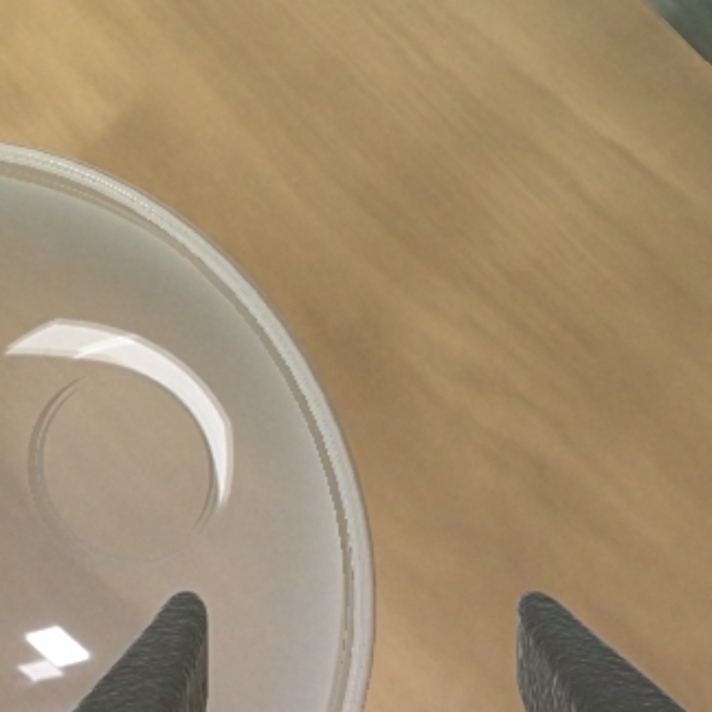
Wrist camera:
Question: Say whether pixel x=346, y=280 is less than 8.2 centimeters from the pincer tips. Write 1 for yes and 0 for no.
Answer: 0

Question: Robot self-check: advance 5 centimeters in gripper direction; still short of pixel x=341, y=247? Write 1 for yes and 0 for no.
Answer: 1

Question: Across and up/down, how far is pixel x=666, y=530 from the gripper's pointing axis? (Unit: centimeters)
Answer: 7.2 centimeters right; 1.4 centimeters down

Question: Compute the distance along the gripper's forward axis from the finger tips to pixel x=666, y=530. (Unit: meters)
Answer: 0.092 meters

